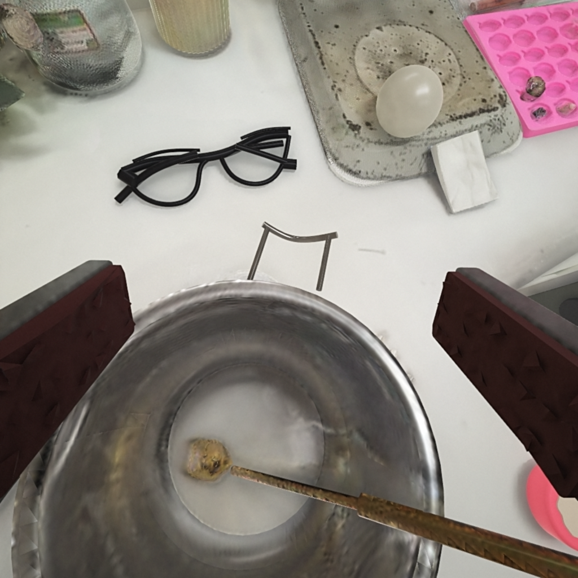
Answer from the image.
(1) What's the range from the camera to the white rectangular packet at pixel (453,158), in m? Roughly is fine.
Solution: 0.26
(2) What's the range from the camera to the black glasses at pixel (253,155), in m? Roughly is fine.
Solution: 0.25
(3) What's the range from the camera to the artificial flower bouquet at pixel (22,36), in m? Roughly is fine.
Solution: 0.20
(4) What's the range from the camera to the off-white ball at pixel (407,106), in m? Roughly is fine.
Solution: 0.22
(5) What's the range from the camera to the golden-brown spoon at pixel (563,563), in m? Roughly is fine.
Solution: 0.08
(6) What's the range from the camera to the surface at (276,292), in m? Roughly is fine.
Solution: 0.11
